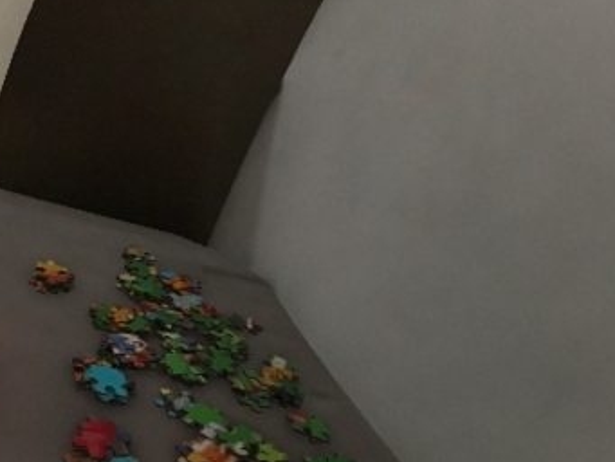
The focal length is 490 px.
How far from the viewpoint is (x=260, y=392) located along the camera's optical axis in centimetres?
37.6

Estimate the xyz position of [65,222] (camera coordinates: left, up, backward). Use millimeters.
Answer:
(262, 9, -490)

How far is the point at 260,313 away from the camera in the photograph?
1.697ft

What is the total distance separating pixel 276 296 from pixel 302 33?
389 millimetres

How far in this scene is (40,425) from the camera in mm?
246

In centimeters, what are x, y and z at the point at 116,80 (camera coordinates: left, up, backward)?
(26.1, 20.0, -61.1)

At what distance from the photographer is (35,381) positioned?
0.275 metres

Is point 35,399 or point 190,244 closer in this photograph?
point 35,399

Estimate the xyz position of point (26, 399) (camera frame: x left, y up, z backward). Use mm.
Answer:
(175, -100, -257)

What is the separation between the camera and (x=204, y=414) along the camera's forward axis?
322mm

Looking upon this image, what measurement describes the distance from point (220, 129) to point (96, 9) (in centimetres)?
25.2

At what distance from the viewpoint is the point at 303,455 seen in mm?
331

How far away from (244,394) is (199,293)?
5.86 inches

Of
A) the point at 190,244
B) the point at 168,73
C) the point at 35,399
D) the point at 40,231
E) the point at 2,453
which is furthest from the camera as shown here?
the point at 168,73

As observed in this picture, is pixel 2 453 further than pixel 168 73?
No

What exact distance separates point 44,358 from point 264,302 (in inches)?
11.06

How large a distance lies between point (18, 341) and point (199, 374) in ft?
0.449

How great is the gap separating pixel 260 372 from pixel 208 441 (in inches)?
4.37

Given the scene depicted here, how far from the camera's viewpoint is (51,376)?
0.287m

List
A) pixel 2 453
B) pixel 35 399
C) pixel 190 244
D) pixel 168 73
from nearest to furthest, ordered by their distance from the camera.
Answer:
pixel 2 453, pixel 35 399, pixel 190 244, pixel 168 73

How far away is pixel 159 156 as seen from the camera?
2.253ft

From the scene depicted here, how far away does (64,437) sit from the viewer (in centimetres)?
24.7
